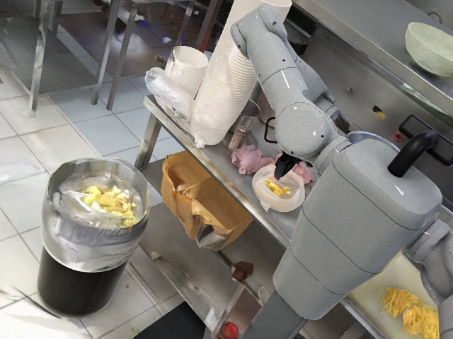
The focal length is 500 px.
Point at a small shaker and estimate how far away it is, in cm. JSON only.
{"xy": [237, 143], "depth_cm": 165.0}
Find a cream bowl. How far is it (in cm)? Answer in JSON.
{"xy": [420, 44], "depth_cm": 121.9}
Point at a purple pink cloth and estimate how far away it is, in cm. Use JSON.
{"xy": [245, 160], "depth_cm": 160.7}
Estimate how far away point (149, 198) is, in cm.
180.6
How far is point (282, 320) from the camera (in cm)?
122.2
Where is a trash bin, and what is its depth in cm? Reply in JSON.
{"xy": [105, 222], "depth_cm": 173.5}
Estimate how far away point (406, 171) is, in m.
0.94
